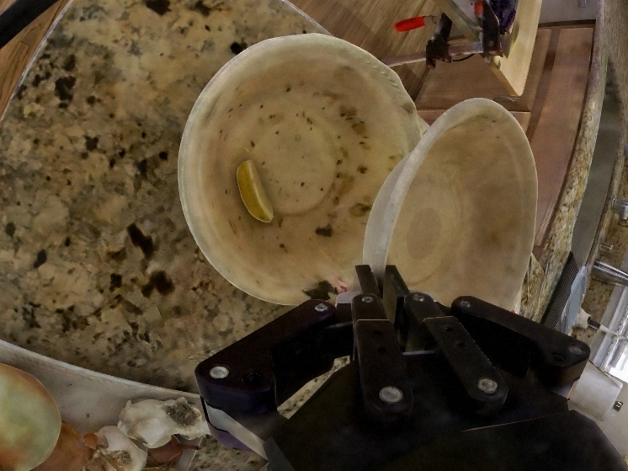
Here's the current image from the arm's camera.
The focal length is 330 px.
1. Give me the depth of the garlic bulb seen at <118, 450>. Measure in meters. Number only.
0.227
2. The lemon wedge seen at <261, 211> vs pixel <348, 310>, which is nearer the lens?
pixel <348, 310>
3. Pixel <109, 404> closer than 0.1 m to the lens? Reply YES or NO.
NO
